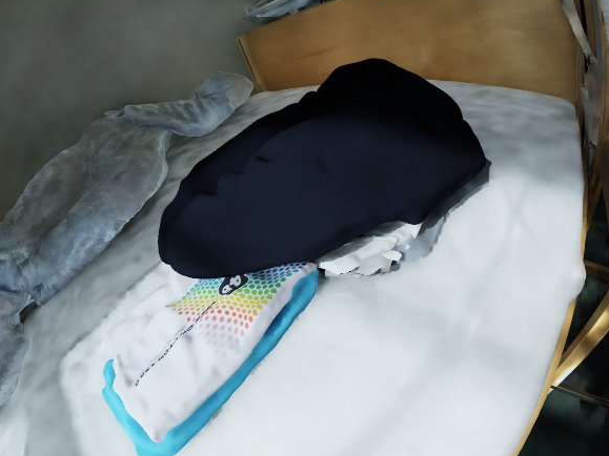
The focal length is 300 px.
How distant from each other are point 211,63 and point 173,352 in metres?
1.511

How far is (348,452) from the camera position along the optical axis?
19.4 cm

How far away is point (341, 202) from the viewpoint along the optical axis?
0.983 ft

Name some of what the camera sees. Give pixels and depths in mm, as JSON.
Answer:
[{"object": "black cloth", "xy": [262, 220], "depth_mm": 334}, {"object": "grey blanket", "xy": [65, 192], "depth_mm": 665}]

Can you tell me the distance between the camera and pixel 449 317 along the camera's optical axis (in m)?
0.266

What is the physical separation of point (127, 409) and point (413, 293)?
332 millimetres

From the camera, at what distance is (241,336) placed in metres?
0.275

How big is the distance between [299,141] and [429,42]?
0.786 meters

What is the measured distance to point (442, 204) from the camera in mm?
369

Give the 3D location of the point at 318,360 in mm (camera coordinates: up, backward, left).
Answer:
(-129, -268, -15)

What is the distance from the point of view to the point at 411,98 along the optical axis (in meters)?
0.402

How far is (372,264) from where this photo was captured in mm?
315

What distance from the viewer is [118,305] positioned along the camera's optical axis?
17.60 inches

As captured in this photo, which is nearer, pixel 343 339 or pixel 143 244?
pixel 343 339

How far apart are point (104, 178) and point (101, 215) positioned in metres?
0.194

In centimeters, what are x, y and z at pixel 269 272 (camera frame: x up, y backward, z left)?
(-5.2, -33.8, 4.0)

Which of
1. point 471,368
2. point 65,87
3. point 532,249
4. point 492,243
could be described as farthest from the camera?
point 65,87

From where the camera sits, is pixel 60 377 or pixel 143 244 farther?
pixel 143 244
